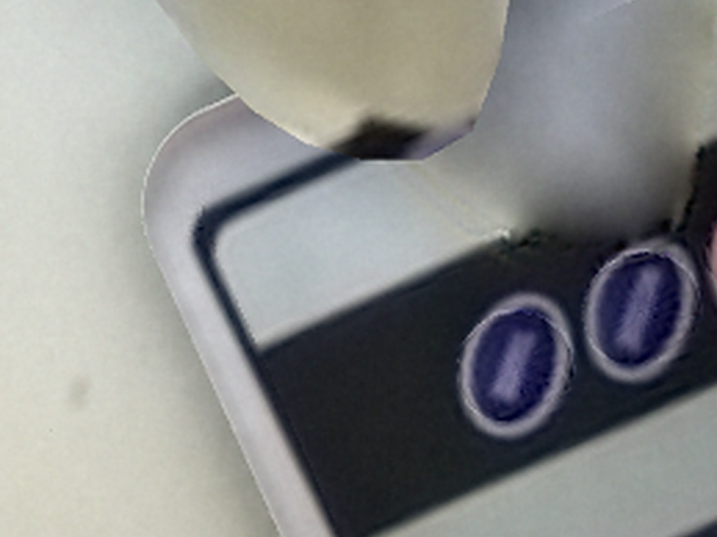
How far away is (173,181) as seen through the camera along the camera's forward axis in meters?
0.16

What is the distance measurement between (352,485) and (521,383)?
22 mm

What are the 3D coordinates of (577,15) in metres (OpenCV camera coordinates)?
(0.023, -0.027, 0.153)

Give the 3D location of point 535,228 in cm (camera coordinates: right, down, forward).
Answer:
(1.9, -0.4, 15.6)

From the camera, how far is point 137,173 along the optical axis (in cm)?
18.0

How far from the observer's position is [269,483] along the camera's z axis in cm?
16.3

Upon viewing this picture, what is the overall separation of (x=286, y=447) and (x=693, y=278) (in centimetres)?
4.8

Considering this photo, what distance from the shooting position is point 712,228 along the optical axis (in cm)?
15.3

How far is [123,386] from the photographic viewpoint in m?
0.18

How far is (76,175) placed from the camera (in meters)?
0.18

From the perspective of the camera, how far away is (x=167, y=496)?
0.19 m

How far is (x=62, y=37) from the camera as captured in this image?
17.8cm

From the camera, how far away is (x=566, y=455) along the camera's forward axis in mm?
157

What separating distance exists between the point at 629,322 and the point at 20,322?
7.6 cm

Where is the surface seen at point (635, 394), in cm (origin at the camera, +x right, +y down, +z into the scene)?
(3.0, 1.4, 15.6)
